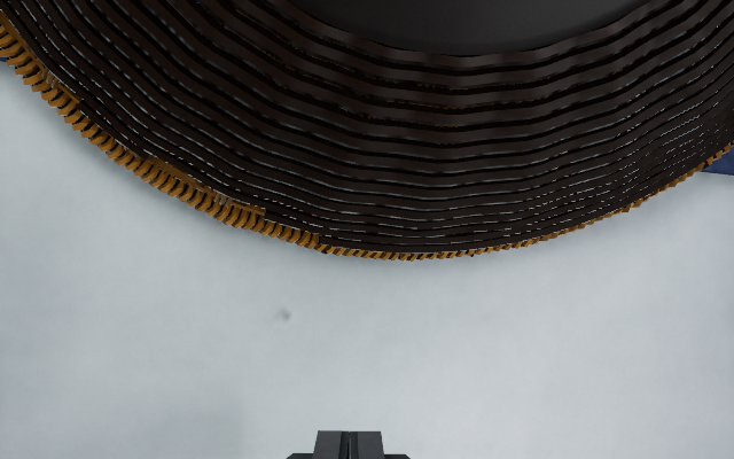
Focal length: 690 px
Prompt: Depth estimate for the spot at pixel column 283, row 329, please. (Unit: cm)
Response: ~22.5 centimeters.

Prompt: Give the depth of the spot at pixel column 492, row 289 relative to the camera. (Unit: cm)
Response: ~23.0 centimeters.

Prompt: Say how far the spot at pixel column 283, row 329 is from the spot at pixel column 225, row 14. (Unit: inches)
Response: ~4.2 inches.

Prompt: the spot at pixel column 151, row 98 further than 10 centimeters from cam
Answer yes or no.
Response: Yes.

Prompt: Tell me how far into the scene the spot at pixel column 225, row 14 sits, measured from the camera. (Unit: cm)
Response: ~15.4 centimeters.

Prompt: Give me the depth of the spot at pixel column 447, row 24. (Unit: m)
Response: ~0.152 meters.

